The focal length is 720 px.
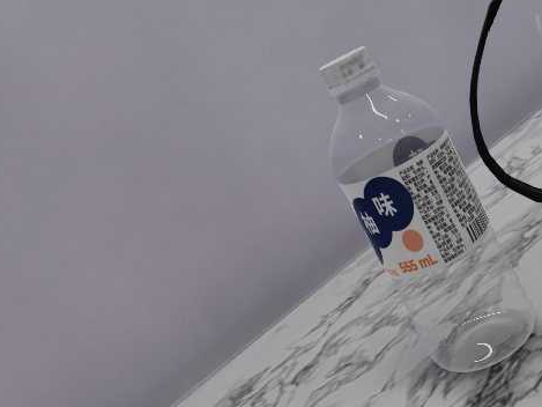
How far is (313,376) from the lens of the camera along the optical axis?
1.727ft

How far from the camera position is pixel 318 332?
0.595 meters

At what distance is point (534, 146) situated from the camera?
739mm

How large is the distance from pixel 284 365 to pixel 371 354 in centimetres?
8.8

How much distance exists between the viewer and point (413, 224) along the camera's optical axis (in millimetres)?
387

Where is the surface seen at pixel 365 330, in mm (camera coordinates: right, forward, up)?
(73, 549, -96)

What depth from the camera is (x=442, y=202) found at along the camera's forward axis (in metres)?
0.385

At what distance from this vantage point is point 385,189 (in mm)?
385

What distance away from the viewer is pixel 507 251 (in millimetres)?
538

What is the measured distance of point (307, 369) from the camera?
542mm

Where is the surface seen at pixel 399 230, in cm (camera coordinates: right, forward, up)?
(7.1, 39.2, -1.5)

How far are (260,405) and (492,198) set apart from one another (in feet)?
0.959
